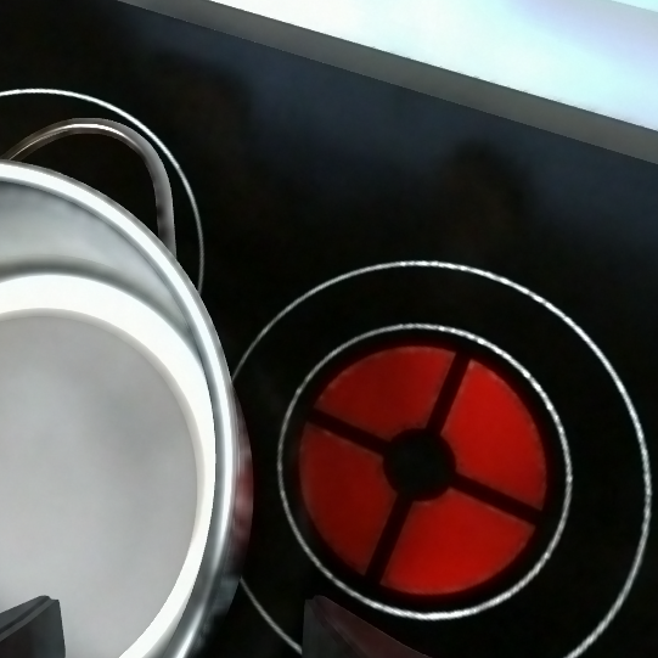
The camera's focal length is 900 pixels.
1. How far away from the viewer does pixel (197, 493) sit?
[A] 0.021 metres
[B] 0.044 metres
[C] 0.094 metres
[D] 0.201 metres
D
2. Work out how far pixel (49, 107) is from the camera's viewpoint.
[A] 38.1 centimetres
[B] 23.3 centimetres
B
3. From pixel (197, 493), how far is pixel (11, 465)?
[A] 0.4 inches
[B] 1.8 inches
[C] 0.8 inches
B
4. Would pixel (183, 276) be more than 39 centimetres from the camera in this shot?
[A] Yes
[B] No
B
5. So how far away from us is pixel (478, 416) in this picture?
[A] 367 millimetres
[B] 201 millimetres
B
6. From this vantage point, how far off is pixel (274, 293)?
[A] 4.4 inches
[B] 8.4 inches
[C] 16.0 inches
B
